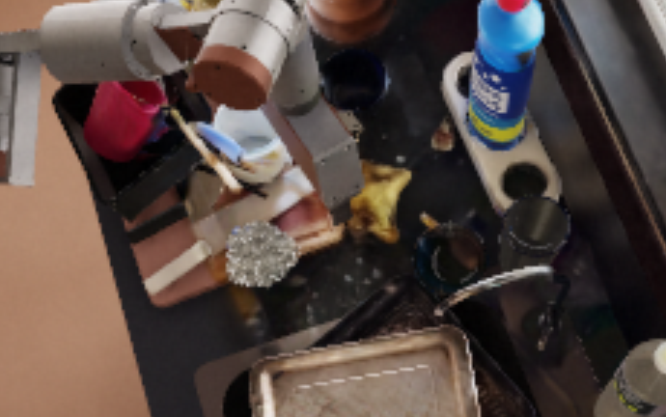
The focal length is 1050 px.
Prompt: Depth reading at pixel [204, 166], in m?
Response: 1.31

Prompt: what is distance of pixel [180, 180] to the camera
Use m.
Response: 1.32

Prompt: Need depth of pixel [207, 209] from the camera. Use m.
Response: 1.30

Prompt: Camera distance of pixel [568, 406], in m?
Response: 1.19

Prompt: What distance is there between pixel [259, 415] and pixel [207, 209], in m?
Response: 0.27

